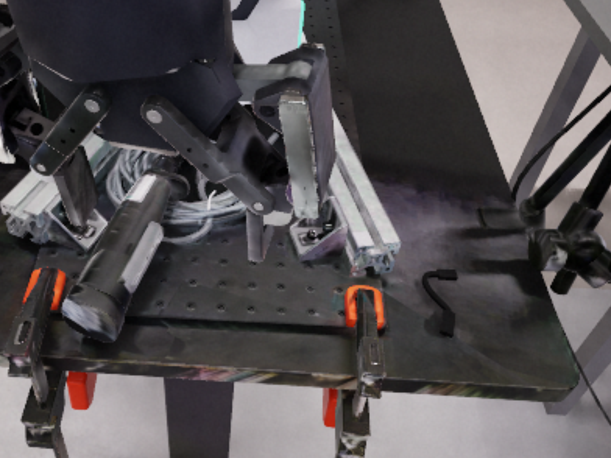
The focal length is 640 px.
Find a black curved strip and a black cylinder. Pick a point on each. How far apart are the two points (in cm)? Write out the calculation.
Black curved strip: at (448, 326), depth ≈ 54.4 cm
Black cylinder: at (141, 240), depth ≈ 53.4 cm
Gap in the image plane ≈ 26.8 cm
Depth gap = 54.4 - 53.4 = 1.0 cm
Total distance = √(gap in the image plane² + depth gap²) = √(26.8² + 1.0²) = 26.8 cm
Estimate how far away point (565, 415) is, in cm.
133.0
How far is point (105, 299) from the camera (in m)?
0.487
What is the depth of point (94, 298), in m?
0.485
